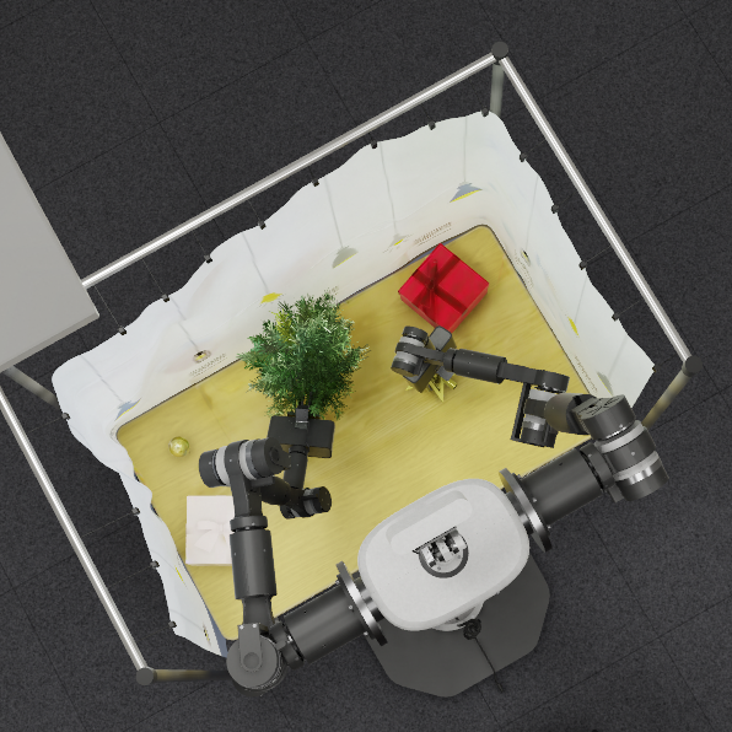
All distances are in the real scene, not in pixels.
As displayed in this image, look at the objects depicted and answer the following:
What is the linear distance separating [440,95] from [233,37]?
2.099 ft

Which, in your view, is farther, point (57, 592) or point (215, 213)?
point (57, 592)

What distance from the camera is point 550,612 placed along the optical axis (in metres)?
4.609

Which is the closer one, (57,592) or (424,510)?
(424,510)

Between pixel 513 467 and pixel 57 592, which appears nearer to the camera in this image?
pixel 513 467

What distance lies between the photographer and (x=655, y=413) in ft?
11.658

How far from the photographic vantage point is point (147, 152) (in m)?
4.908

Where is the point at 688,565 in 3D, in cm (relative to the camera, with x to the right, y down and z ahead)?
(89.1, 55.2, 461.3)

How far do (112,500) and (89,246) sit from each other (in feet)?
2.454

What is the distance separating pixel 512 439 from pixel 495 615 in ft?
3.841

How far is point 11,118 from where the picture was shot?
494.9cm

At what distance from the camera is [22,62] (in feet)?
16.337

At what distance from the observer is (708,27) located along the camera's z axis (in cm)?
489.0

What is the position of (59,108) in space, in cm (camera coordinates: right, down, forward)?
(-90.8, -76.2, 494.7)

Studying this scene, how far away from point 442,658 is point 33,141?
1922mm

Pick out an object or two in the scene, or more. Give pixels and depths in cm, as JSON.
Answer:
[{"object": "red gift box lid", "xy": [450, 292], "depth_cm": 392.4}]

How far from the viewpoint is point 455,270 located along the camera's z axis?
12.903 feet

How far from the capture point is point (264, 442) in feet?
10.595
